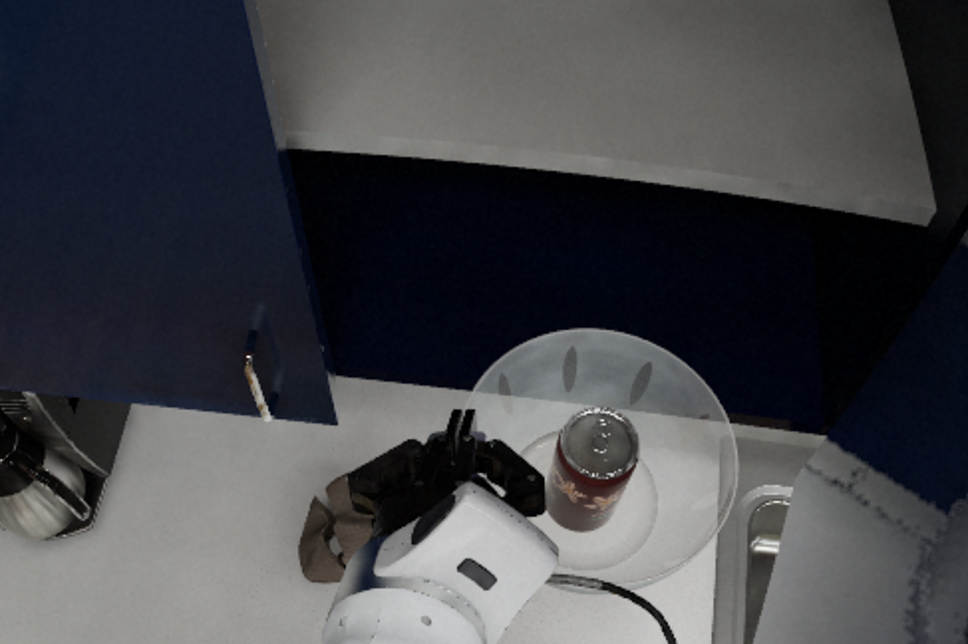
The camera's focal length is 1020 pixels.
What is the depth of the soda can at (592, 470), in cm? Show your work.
Real size ≈ 5.4 cm
Endpoints: (554, 453), (625, 486)
Size in pixels = √((625 − 554)² + (486 − 453)²) = 78 px
Depth = focal length × real size ÷ size in pixels = 1020 × 5.4 ÷ 78 = 70.6 cm
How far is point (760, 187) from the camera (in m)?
0.59
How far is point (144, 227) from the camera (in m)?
0.67
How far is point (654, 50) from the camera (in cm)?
63.9
